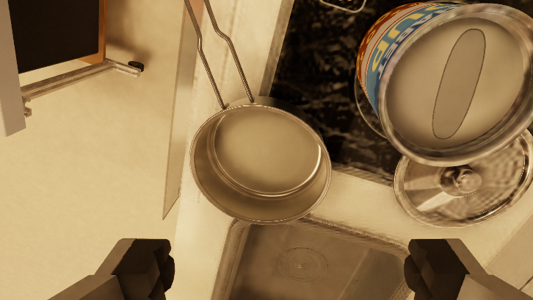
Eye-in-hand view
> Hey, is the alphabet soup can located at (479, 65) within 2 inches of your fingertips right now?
No.
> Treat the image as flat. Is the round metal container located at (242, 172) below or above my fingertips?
Above.
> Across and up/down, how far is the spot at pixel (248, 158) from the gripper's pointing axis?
Left: 1.1 inches, down: 1.1 inches.
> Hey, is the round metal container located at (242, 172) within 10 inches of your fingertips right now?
Yes.
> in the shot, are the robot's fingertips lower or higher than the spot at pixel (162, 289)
Higher.
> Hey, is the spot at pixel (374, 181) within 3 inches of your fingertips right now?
No.
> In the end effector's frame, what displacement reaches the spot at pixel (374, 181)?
Right: 2.7 inches, down: 1.8 inches, forward: 5.0 inches.
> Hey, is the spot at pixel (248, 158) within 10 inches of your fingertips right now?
Yes.
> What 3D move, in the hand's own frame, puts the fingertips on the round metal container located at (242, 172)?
Left: 1.3 inches, down: 1.6 inches, forward: 5.3 inches.
